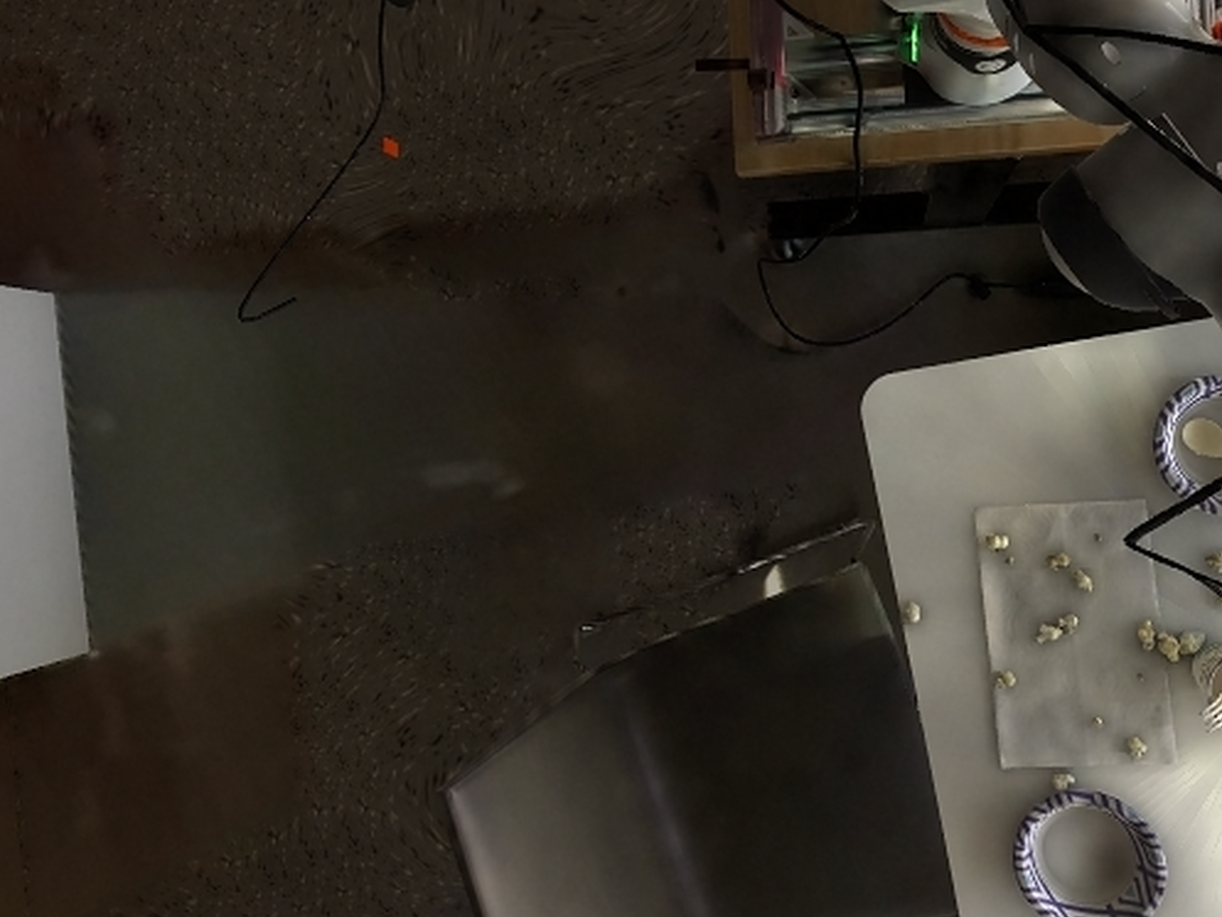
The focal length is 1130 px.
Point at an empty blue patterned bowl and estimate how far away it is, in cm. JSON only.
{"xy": [1060, 869], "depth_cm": 122.6}
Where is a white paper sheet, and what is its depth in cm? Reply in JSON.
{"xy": [1058, 731], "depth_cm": 123.7}
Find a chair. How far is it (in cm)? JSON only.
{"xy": [726, 827], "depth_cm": 162.4}
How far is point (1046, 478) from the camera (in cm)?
126.3
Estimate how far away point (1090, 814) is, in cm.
122.3
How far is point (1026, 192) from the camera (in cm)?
187.7
